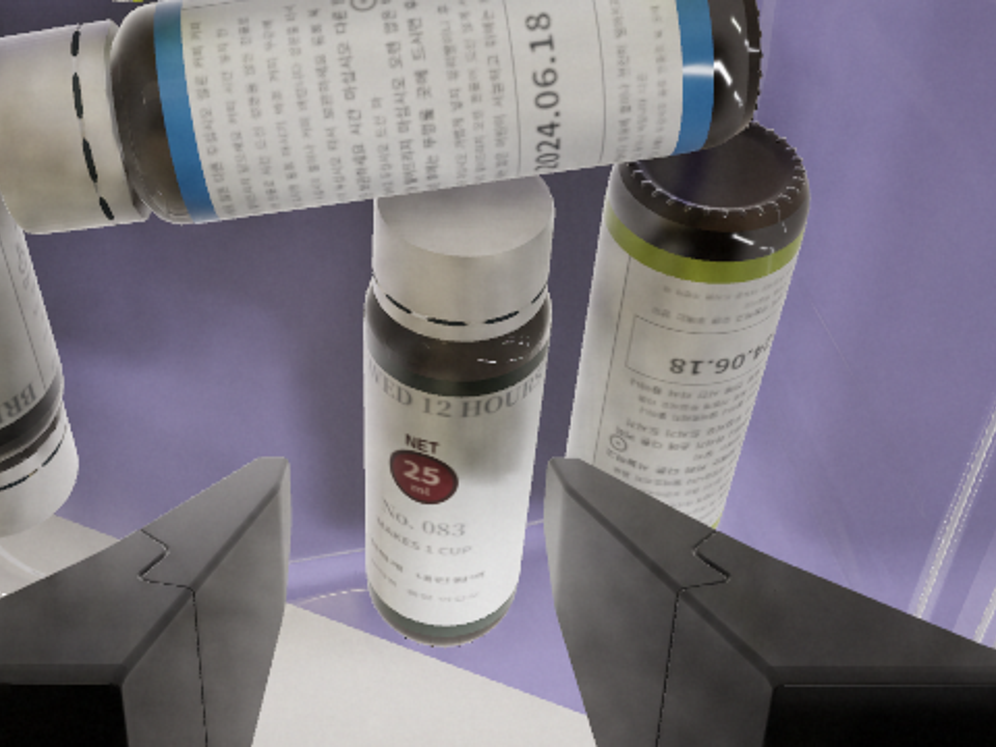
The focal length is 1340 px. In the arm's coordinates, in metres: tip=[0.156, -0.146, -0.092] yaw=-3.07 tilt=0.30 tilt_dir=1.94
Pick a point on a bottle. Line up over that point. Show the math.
Bottle: pixel (434, 565)
Where the gripper would land: (414, 459)
Offset right in the image ≈ 0.002 m
Offset up in the image ≈ -0.021 m
Image right, in the arm's axes = (cos(yaw), sin(yaw)) = (cos(-3.07), sin(-3.07)) = (-0.997, -0.072)
Image up, in the arm's axes = (-sin(yaw), cos(yaw)) = (0.072, -0.997)
Move = offset right × image right + offset up × image up = 0.002 × (-0.997, -0.072) + (-0.021) × (0.072, -0.997) = (-0.004, 0.021) m
Target = tip + move = (0.156, -0.146) + (-0.004, 0.021) = (0.152, -0.125) m
Length of the move = √((-0.004)² + 0.021²) = 0.021 m
Lined up to begin with (within 0.02 m)? 0.021 ≥ 0.02, so no
